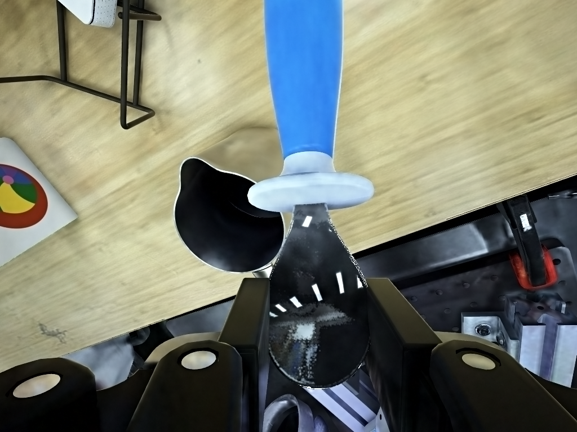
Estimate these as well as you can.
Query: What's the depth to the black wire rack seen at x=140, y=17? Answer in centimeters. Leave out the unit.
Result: 20.2
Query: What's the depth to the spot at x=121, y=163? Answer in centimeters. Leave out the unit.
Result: 29.0
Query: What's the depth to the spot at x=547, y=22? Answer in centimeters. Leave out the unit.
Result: 19.6
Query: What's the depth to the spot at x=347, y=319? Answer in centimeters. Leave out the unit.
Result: 8.5
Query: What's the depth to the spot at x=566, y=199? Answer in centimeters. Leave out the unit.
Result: 28.5
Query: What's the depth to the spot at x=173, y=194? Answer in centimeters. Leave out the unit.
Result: 29.5
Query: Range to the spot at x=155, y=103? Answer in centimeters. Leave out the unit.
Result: 26.0
